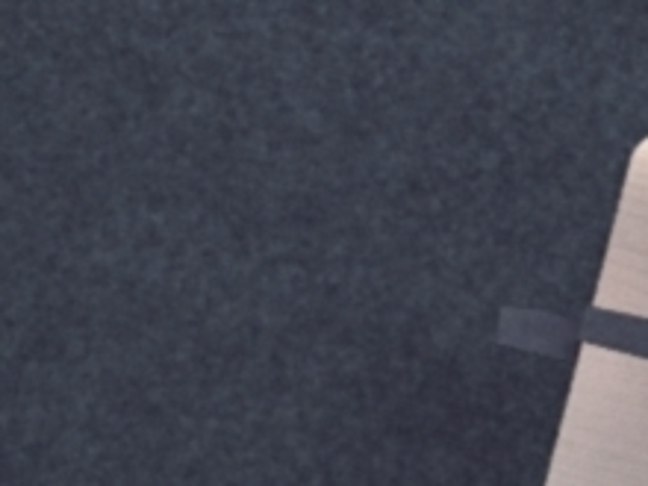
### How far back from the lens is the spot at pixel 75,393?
6.6 ft

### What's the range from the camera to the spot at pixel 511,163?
6.9 ft

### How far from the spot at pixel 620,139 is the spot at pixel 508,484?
1.0 ft

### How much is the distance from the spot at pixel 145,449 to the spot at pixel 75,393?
0.2 ft

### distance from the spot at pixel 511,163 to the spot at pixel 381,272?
0.4 ft

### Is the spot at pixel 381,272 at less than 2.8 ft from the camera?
no

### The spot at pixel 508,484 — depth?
6.6 ft

